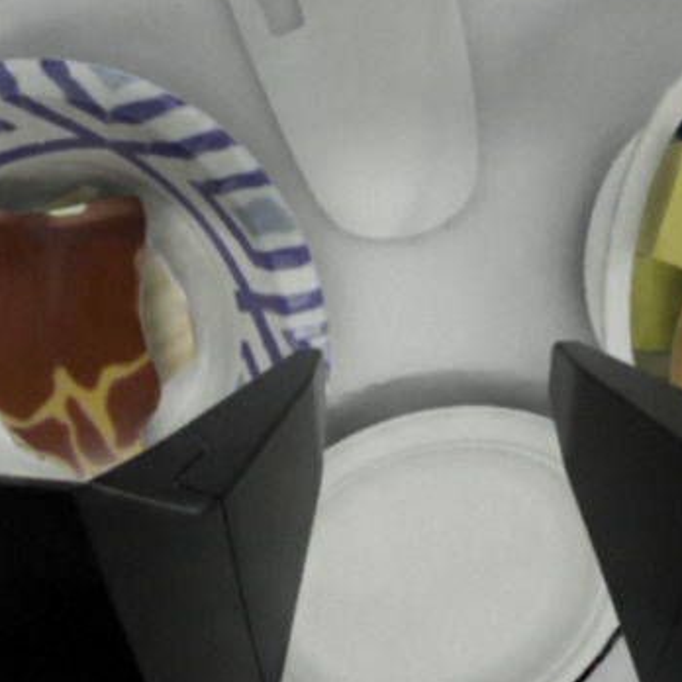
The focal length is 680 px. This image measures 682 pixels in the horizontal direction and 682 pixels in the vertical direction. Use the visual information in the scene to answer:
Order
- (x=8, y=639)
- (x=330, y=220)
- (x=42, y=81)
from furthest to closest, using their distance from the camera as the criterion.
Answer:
(x=330, y=220)
(x=42, y=81)
(x=8, y=639)

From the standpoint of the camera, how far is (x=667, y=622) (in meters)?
0.068

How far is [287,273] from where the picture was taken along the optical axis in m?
0.161

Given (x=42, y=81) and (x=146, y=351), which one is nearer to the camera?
(x=42, y=81)

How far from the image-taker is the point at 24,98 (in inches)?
5.56

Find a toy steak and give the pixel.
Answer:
(71, 389)

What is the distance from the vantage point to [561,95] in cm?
19.9

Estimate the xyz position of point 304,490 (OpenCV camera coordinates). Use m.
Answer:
(-0.005, 0.020, 0.091)

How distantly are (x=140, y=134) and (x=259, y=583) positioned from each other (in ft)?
0.381

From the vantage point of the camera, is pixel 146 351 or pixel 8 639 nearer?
pixel 8 639

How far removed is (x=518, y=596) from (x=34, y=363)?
0.615 ft

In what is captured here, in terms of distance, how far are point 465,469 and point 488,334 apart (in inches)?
1.82

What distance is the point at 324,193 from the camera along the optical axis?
0.632 feet

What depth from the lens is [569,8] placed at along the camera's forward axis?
7.54 inches

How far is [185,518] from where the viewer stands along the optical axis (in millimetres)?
52

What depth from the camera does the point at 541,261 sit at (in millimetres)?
211

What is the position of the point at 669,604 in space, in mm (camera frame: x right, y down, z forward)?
(36, 31, 67)

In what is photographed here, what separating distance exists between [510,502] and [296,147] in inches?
5.48

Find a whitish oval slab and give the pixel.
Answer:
(373,161)
